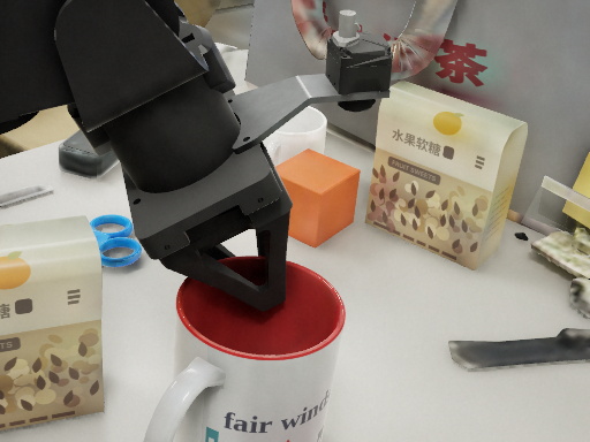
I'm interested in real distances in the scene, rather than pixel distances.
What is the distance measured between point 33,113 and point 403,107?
0.326 m

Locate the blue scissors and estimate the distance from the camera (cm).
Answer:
(120, 242), 65.3 cm

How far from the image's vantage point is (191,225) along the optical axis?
0.387 metres

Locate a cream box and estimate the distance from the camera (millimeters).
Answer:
(458, 174), 643 millimeters

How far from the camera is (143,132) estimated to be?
0.385m

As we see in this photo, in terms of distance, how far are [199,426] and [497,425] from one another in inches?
7.60

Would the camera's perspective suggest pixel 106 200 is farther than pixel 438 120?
Yes

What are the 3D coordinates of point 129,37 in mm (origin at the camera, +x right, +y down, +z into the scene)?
(-64, -71, 351)

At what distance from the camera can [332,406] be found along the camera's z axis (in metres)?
0.537

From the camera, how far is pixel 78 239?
458mm

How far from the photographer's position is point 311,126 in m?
0.754

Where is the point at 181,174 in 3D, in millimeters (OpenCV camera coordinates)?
(-50, -21, 399)

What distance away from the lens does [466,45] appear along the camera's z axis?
26.21 inches

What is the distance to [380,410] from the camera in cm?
53.8

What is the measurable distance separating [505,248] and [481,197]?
0.259ft

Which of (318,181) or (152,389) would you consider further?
(318,181)

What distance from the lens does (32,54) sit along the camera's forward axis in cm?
35.4

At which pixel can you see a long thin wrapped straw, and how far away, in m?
(21, 196), 0.701 m

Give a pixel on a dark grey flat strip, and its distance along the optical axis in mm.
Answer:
(476, 353), 586 mm

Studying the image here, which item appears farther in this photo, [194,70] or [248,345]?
[248,345]

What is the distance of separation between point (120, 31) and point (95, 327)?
0.188 metres
